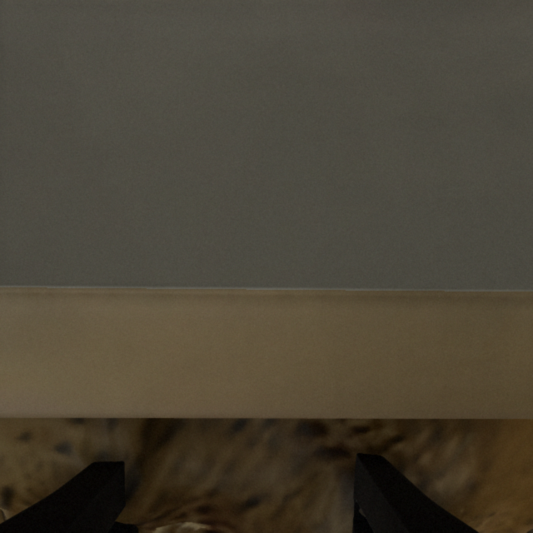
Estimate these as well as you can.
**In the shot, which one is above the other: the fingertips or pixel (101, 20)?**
Pixel (101, 20)

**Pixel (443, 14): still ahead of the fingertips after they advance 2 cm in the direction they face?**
Yes

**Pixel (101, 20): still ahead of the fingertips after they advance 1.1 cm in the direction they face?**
Yes

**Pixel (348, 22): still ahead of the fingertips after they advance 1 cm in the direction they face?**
Yes

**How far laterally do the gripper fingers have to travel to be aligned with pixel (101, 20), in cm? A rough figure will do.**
Left 3 cm

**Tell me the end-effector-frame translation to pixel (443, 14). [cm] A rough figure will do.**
Right 5 cm, up 10 cm, forward 4 cm

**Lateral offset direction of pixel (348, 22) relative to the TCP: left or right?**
Right

